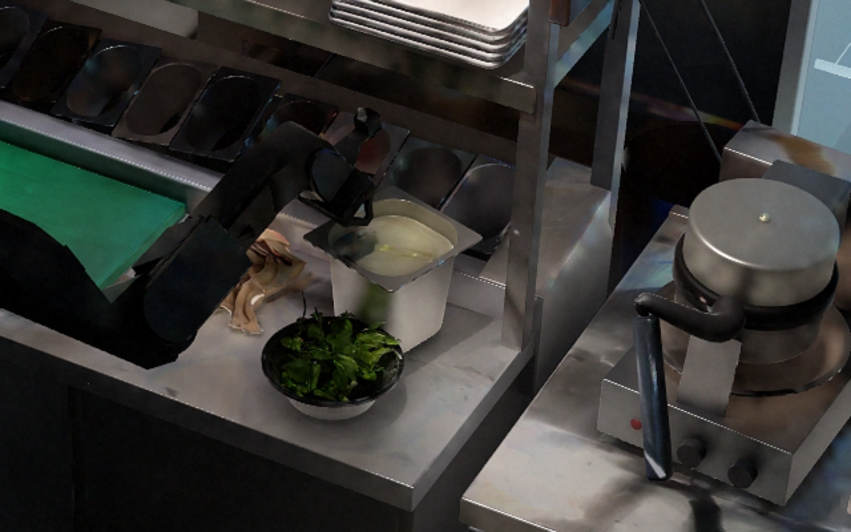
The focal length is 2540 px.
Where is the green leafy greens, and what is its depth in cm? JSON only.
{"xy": [323, 391], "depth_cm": 314.4}
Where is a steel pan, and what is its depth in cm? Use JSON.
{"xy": [416, 270], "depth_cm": 315.1}
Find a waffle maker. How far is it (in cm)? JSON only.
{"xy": [721, 357], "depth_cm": 298.1}
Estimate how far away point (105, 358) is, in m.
3.212
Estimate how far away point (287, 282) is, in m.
3.340
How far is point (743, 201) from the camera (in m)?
3.011
